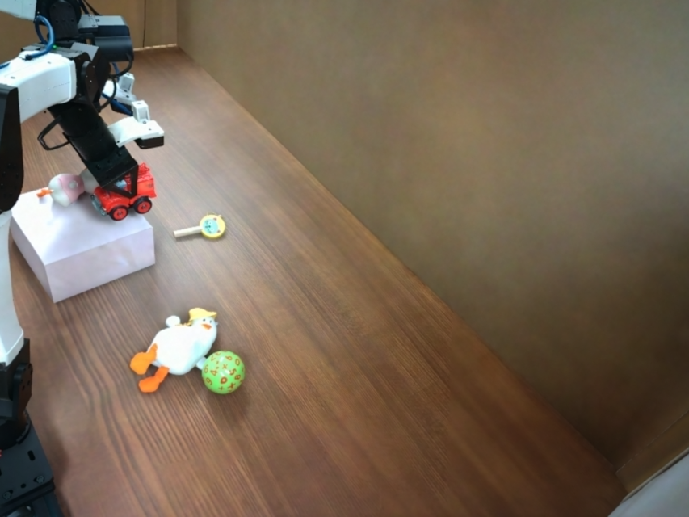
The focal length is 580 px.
distance the green ball at pixel x=228, y=375 to the red toy fire truck at pixel x=144, y=188 - 35.5 cm
direct distance pixel x=551, y=184–the white duck toy at pixel x=178, y=355 - 62.1 cm
distance from camera to the green ball at pixel x=228, y=375 - 87.0 cm
measured depth of the red toy fire truck at pixel x=144, y=188 - 97.3 cm
nearest pick (the white duck toy at pixel x=178, y=355, pixel x=455, y=380) - the white duck toy at pixel x=178, y=355
line length pixel x=251, y=492 to pixel x=455, y=380 - 40.3 cm
estimated depth of pixel x=413, y=492 - 85.5 cm
